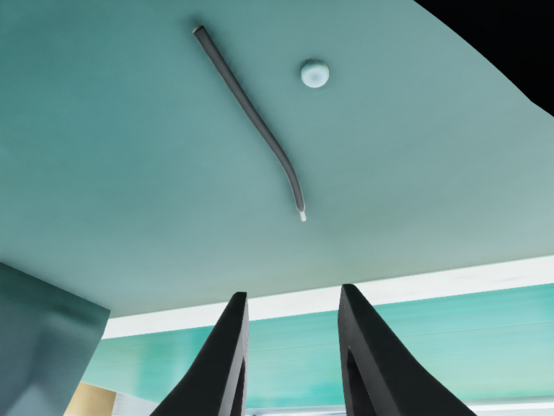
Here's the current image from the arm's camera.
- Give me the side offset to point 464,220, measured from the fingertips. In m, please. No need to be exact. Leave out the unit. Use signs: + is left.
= -0.08
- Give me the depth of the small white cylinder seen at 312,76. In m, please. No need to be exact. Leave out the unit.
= 0.11
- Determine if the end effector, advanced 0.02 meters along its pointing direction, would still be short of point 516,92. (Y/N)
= Y
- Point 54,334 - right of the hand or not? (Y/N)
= N
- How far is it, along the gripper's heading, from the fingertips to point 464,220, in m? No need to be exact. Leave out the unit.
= 0.07
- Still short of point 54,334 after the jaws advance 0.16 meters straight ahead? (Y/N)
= N
